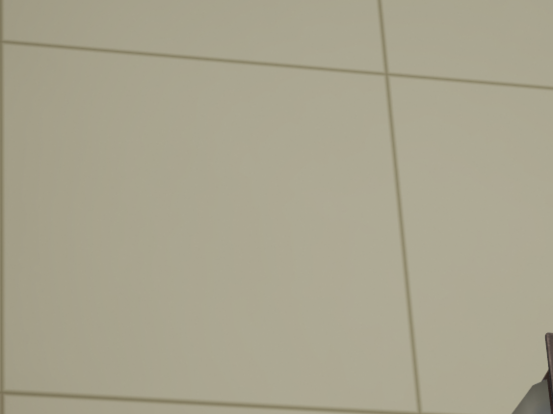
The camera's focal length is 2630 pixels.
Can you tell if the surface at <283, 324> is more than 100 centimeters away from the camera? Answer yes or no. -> yes
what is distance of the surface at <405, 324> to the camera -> I'd say 259 centimeters.
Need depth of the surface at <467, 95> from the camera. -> It's roughly 276 centimeters from the lens.
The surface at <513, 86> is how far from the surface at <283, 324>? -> Somewhere around 41 centimeters.
